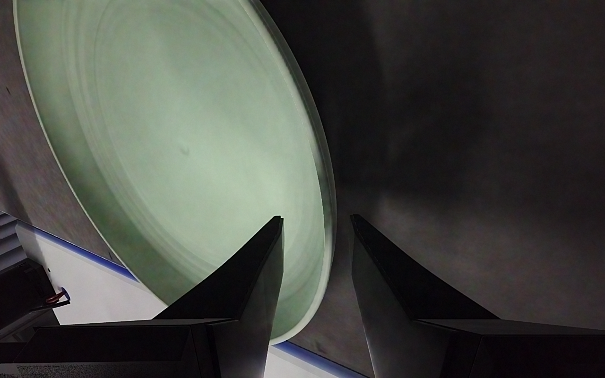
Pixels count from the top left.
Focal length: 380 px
Question: Estimate the distance between the camera and the surface at (x=391, y=268). [mm] Number only.
Answer: 90

Question: Estimate the distance between the camera and the surface at (x=142, y=104). [mm] Number only.
Answer: 190

Question: Estimate the distance between the camera and the surface at (x=518, y=97). [mm] Number only.
Answer: 96

Question: Estimate the distance between the camera and the surface at (x=429, y=242). [mm] Number only.
Answer: 130

Question: Estimate the distance between the camera and the surface at (x=17, y=94). [mm] Number only.
Answer: 300

